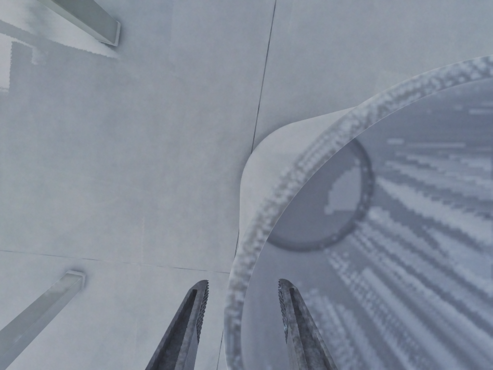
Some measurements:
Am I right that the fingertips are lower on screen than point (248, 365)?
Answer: No.
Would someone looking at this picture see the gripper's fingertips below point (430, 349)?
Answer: No.
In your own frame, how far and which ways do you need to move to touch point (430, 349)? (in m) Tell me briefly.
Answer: Point (430, 349) is 0.150m to the right, 0.098m down and 0.031m forward.
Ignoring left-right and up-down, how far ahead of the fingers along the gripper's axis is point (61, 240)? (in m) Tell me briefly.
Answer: Something like 0.185m.
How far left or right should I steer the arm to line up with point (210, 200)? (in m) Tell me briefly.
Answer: From here, 0.049m to the left.
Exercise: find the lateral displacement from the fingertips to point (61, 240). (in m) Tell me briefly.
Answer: That's 0.255m to the left.
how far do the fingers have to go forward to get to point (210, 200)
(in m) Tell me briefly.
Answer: Roughly 0.209m.
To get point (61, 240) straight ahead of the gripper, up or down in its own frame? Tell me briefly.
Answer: It's down.
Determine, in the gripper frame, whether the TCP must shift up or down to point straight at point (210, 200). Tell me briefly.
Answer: You'd move down.
